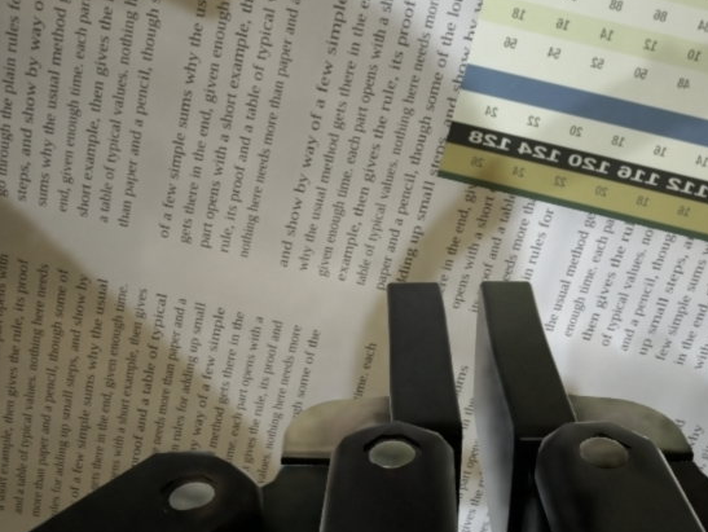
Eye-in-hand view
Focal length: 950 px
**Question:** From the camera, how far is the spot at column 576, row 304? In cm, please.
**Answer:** 20.2 centimetres

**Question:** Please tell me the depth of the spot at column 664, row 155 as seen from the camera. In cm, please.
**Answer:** 18.6 centimetres

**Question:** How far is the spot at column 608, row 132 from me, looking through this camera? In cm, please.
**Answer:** 18.5 centimetres

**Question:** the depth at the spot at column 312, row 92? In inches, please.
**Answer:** 7.3 inches

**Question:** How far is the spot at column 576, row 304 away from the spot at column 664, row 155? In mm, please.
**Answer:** 36 millimetres

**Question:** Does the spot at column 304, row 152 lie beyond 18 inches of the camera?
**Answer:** no

